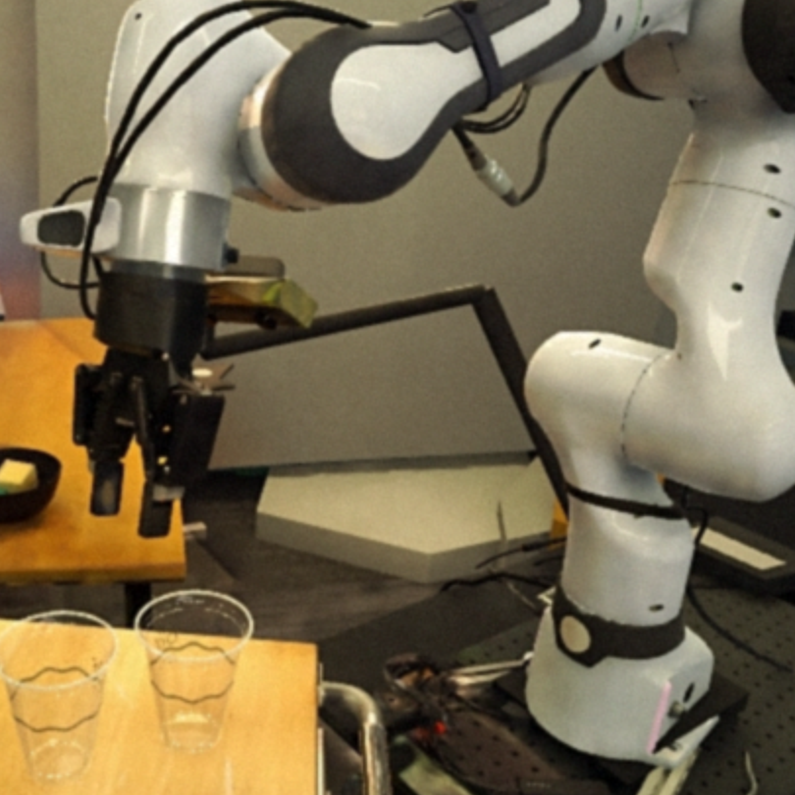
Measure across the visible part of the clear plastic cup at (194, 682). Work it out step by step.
Real size ≈ 12.8 cm
Opposite edges: (194, 591), (194, 753)
Apparent size = 753 - 591 = 162 px
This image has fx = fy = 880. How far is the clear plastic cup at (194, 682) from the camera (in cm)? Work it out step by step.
Depth = focal length · real size / apparent size = 880 · 12.8 / 162 = 69.5 cm
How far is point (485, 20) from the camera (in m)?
0.522
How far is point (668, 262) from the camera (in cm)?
75.2
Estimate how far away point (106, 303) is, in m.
0.558
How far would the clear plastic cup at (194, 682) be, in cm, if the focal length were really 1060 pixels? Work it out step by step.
Depth = focal length · real size / apparent size = 1060 · 12.8 / 162 = 83.8 cm
